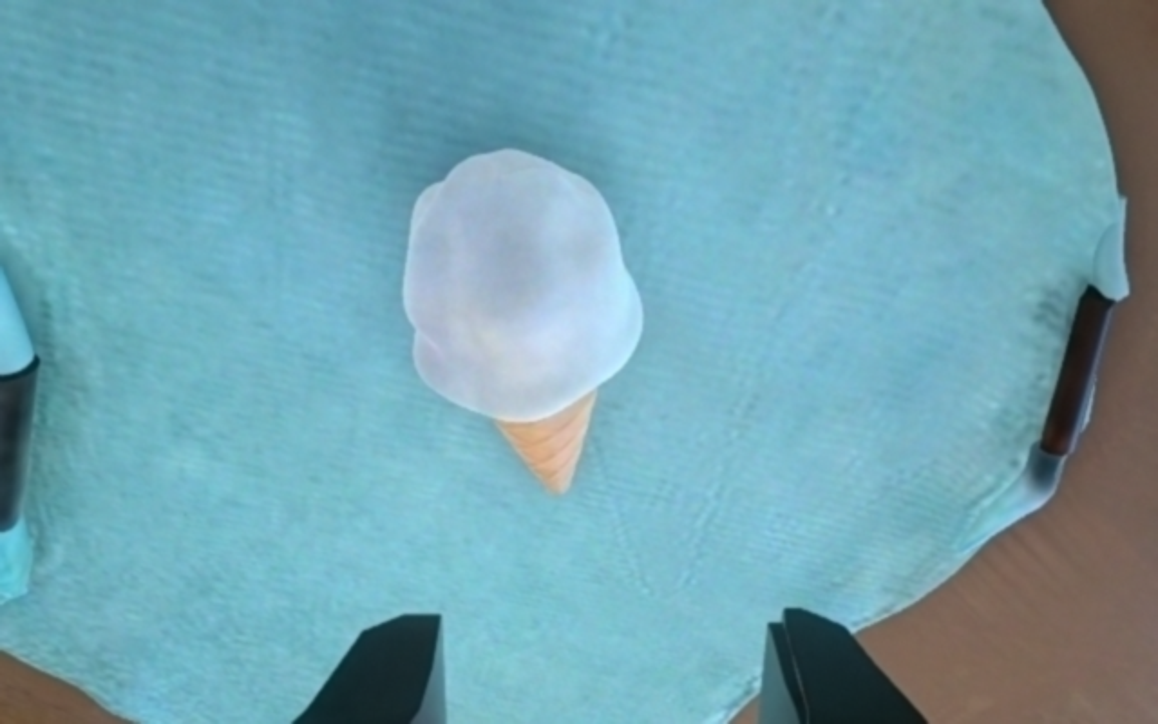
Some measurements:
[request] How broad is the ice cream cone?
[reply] 41 mm
